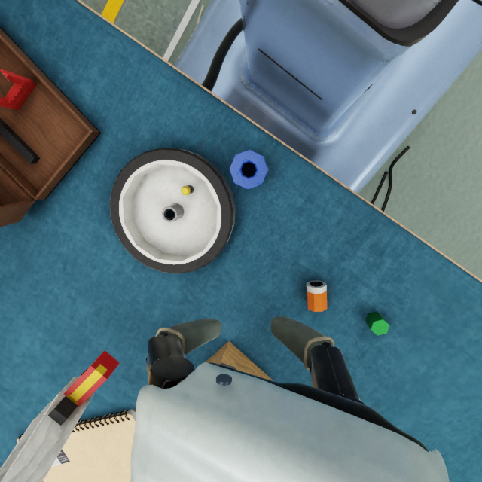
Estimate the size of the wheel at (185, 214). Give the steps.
Physical size ≈ 14.0 cm
Edges: (112, 189), (231, 231)
Size in pixels = √((231 − 112)² + (231 − 189)²) = 126 px
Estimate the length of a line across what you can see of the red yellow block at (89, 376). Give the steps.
Physical size ≈ 1.6 cm
Edges: (84, 371), (99, 386)
Size in pixels = √((99 − 84)² + (386 − 371)²) = 21 px
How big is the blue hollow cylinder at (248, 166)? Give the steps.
Physical size ≈ 3.5 cm
Edges: (240, 185), (256, 152)
Size in pixels = √((256 − 240)² + (185 − 152)²) = 37 px
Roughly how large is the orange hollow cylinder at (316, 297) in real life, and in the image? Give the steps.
Physical size ≈ 3.7 cm
Edges: (316, 280), (316, 311)
Size in pixels = 311 − 280 = 31 px
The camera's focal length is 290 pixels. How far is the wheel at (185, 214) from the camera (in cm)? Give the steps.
Distance from the camera = focal length × physical size ÷ size in pixels = 290 × 14.0 ÷ 126 = 32.2 cm
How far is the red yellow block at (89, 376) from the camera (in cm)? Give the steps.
Distance from the camera = focal length × physical size ÷ size in pixels = 290 × 1.6 ÷ 21 = 22.1 cm
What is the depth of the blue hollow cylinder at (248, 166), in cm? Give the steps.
Distance from the camera = focal length × physical size ÷ size in pixels = 290 × 3.5 ÷ 37 = 27.4 cm
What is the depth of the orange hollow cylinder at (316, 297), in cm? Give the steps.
Distance from the camera = focal length × physical size ÷ size in pixels = 290 × 3.7 ÷ 31 = 34.6 cm
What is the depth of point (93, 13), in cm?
30.3
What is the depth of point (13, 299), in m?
0.402
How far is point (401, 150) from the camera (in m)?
1.032
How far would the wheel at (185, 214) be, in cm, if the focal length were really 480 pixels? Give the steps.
Distance from the camera = focal length × physical size ÷ size in pixels = 480 × 14.0 ÷ 126 = 53.3 cm
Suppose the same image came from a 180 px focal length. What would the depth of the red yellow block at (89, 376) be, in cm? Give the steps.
Distance from the camera = focal length × physical size ÷ size in pixels = 180 × 1.6 ÷ 21 = 13.7 cm
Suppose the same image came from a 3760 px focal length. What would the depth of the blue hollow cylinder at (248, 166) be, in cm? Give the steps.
Distance from the camera = focal length × physical size ÷ size in pixels = 3760 × 3.5 ÷ 37 = 355.7 cm
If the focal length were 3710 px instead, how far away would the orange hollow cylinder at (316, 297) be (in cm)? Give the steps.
Distance from the camera = focal length × physical size ÷ size in pixels = 3710 × 3.7 ÷ 31 = 442.8 cm
